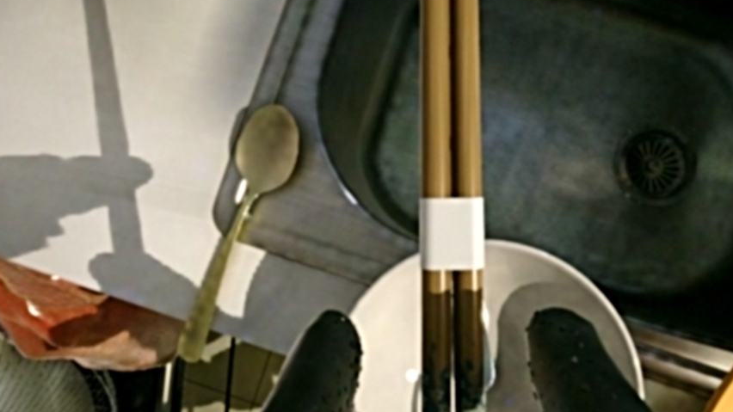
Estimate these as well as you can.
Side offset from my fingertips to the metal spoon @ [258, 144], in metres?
0.12 to the left

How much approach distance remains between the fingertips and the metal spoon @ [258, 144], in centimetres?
20

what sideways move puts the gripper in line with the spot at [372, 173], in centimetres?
6 to the left

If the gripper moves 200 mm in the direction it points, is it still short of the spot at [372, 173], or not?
yes

